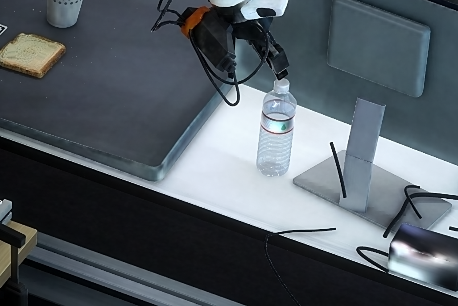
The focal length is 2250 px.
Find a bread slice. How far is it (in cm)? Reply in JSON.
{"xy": [59, 48], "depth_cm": 418.9}
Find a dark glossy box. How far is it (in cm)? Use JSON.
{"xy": [417, 249], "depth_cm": 375.3}
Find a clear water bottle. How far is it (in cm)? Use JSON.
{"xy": [281, 138], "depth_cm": 390.9}
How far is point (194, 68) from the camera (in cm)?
419.5
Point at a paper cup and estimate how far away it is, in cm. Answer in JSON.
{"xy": [65, 6], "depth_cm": 421.8}
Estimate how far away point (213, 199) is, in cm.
390.8
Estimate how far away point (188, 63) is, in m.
4.205
